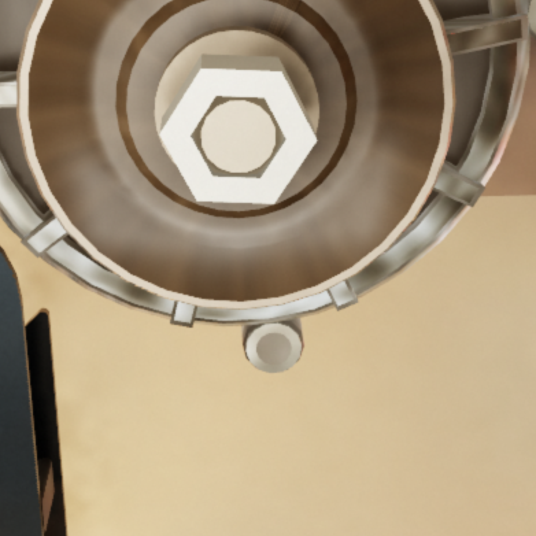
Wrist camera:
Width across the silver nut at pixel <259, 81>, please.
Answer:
2.4 centimeters.
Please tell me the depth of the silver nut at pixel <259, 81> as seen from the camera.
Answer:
19.5 centimeters.
